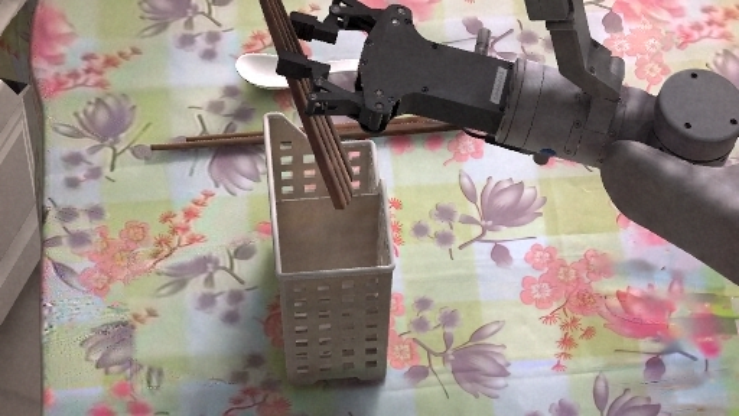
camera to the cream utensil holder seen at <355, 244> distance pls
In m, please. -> The cream utensil holder seen at <355, 244> sits about 1.82 m away.
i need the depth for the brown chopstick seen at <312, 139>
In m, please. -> That's 1.63 m.
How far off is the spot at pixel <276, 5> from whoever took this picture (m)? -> Approximately 1.53 m.
